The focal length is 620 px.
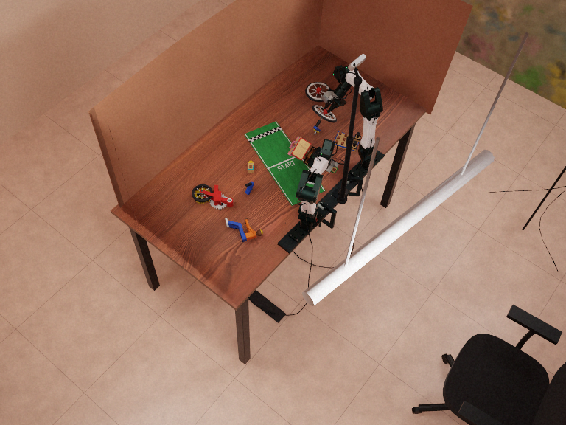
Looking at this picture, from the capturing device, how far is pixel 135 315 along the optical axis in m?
3.746

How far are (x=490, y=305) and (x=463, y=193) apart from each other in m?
0.847

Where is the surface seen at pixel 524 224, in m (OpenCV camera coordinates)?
(1.636, 0.082, 4.192)

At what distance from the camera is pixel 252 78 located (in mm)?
3404

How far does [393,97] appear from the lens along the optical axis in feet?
11.586

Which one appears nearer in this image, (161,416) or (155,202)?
(155,202)

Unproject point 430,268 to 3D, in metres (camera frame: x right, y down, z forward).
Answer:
(0.948, 0.359, 3.988)

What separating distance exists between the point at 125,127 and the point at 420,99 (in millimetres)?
1668

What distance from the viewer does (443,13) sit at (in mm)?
2994

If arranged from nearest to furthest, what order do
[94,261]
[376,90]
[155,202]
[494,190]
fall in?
[376,90], [155,202], [94,261], [494,190]

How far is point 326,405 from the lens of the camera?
349.2cm

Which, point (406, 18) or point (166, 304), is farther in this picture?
point (166, 304)

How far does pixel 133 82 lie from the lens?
260.2 centimetres

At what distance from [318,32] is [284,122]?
2.107 feet

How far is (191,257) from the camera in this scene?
2932mm

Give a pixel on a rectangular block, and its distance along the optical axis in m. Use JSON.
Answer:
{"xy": [301, 149], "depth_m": 3.041}

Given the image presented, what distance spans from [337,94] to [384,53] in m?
0.503

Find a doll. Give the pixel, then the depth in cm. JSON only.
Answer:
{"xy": [235, 226], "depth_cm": 301.1}

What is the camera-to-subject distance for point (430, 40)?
315.5 cm
